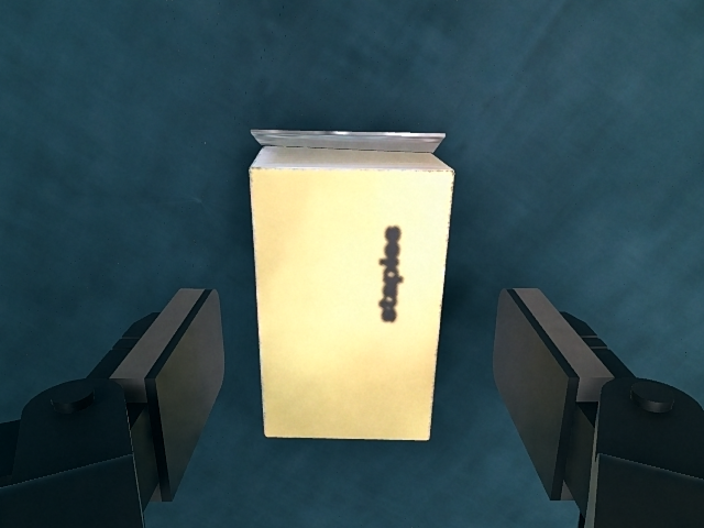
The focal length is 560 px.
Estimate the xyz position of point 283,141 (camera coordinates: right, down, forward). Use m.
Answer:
(-0.014, -0.024, 0.111)

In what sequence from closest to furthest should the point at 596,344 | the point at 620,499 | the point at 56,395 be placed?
the point at 620,499, the point at 56,395, the point at 596,344

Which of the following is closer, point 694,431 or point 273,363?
point 694,431

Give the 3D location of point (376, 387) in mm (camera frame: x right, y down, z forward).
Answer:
(5, 25, 114)

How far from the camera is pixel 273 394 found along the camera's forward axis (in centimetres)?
11.5

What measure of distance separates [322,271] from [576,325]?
49 millimetres

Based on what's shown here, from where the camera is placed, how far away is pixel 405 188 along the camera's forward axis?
100mm

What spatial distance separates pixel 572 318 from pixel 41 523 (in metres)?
0.092

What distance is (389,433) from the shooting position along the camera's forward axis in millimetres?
118

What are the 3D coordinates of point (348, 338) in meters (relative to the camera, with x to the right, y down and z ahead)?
(-0.001, 0.015, 0.110)

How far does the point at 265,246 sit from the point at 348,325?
0.073 ft

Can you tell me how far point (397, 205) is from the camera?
101mm

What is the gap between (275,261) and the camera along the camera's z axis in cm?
10.5

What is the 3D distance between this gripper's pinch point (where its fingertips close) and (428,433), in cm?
2.6

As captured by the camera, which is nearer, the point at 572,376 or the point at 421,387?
the point at 572,376

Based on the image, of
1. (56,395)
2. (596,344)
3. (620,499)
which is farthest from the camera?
(596,344)

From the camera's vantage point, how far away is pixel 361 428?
0.385ft

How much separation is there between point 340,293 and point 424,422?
0.034m

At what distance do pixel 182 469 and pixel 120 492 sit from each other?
44 millimetres

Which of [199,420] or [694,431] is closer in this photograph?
[694,431]

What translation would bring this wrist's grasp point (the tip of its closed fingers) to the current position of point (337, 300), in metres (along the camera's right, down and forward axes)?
(-0.004, -0.008, -0.009)

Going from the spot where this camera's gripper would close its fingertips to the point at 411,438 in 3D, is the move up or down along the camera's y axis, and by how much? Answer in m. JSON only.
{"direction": "down", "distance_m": 0.022}

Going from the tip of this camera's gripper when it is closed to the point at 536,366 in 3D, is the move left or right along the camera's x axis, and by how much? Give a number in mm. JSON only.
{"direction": "right", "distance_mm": 29}

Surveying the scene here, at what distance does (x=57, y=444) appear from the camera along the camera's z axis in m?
0.064

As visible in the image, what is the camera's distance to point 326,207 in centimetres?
10.2

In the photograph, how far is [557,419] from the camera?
0.277ft
